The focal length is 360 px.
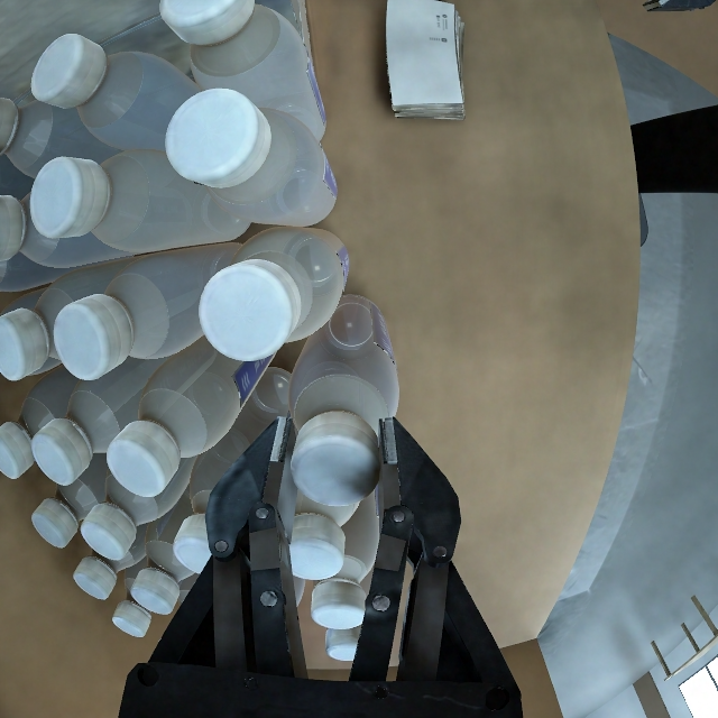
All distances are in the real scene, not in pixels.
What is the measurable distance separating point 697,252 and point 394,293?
1.715 meters

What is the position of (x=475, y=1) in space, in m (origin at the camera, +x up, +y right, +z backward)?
(0.341, 0.111, -0.203)

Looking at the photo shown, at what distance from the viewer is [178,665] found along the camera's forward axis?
0.151ft

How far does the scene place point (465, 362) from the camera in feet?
1.084

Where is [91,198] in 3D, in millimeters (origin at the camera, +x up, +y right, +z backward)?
(59, -98, -95)

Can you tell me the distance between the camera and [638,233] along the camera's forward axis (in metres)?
0.281

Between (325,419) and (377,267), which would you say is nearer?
(325,419)

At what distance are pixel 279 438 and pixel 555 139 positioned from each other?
0.343 m

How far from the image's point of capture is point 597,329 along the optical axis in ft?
1.044

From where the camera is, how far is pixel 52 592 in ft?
0.508

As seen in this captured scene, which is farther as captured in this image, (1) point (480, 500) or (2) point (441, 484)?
(1) point (480, 500)

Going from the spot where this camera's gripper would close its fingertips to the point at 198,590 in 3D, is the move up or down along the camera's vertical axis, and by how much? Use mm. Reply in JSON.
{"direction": "down", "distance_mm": 30}

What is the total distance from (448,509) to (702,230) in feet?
6.192

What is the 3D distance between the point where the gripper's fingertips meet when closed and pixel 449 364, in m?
0.221

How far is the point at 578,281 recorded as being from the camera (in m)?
0.301

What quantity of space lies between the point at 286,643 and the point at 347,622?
13.5 cm

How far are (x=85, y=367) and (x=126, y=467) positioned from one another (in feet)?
0.156

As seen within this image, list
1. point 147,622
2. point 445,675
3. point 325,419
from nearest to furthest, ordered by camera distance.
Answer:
point 445,675 < point 325,419 < point 147,622

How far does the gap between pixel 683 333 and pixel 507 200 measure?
64.78 inches

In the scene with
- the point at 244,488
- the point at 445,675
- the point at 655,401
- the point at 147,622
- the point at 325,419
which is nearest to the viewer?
the point at 445,675

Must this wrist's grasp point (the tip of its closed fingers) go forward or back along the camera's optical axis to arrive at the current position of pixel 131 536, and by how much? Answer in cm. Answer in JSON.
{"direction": "forward", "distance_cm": 2.9}

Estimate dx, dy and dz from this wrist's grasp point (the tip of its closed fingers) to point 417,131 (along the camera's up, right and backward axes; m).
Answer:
(0.226, 0.058, -0.124)

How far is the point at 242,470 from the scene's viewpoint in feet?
0.347

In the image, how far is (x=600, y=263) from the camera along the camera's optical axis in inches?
11.57

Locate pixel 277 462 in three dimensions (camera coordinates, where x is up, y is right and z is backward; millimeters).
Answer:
(-33, -26, -109)

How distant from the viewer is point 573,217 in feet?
0.916

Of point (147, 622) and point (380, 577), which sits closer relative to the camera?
point (380, 577)
